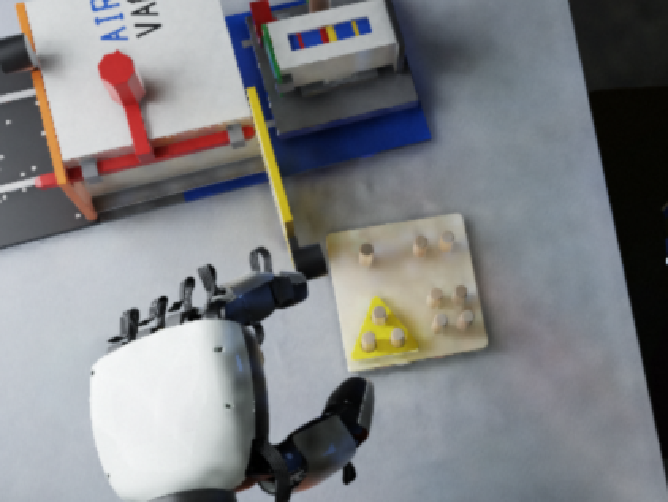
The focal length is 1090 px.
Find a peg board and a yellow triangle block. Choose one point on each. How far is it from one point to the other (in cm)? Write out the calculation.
Peg board: at (450, 312), depth ≈ 82.8 cm
Yellow triangle block: at (383, 330), depth ≈ 81.0 cm
Gap in the image plane ≈ 5.0 cm
Depth gap = 82.8 − 81.0 = 1.8 cm
Distance = √(gap in the image plane² + depth gap²) = √(5.0² + 1.8²) = 5.3 cm
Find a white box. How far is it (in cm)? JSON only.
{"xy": [185, 72], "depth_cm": 75.3}
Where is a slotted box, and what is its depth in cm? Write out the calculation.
Pixel: (382, 46)
Opposite edges: (265, 49), (398, 23)
Size in the image = √((398 − 265)² + (49 − 23)²) = 136 px
True size ≈ 9.9 cm
Depth = focal length × true size ÷ size in the image = 1090 × 9.9 ÷ 136 = 79.3 cm
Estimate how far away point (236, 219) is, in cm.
83.7
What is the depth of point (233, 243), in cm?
83.2
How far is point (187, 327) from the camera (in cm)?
56.0
